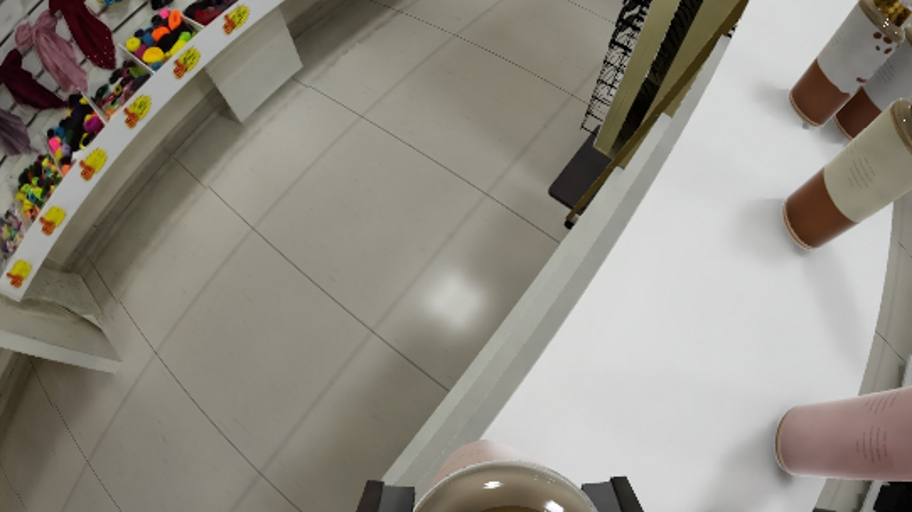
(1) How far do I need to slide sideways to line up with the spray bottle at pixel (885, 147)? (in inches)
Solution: right by 7.8 inches
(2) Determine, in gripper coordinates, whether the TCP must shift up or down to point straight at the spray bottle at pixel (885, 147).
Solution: up
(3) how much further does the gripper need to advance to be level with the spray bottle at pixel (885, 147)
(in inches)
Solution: 3.0 inches
